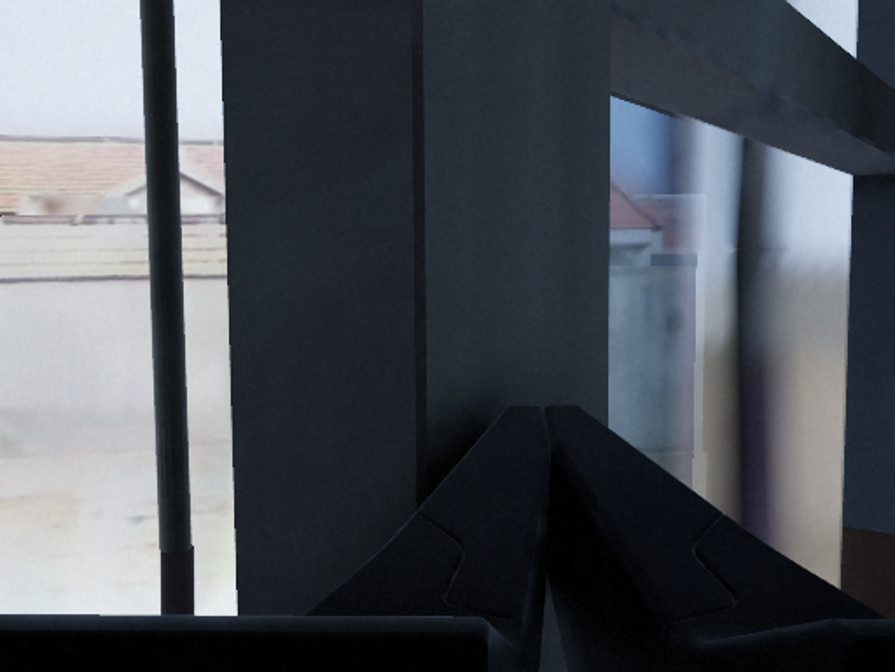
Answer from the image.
(1) What is the depth gap between the gripper fingertips and the spot at pixel <565, 394>, along the approach direction only?
Solution: approximately 1.6 centimetres
(2) to get to the spot at pixel <845, 482>, which way does the gripper go and how far on each axis
Solution: right by 15.1 centimetres / down by 15.6 centimetres / forward by 24.3 centimetres
(3) By how much should the gripper move forward to bring its tips level with the spot at pixel <871, 135>?
Solution: approximately 18.9 centimetres
(4) Does the spot at pixel <871, 135> appear on the left or right relative to the tool tip?
Solution: right
(5) wrist camera vertical offset from the gripper axis to the spot at pixel <871, 135>
Solution: up by 0.1 centimetres
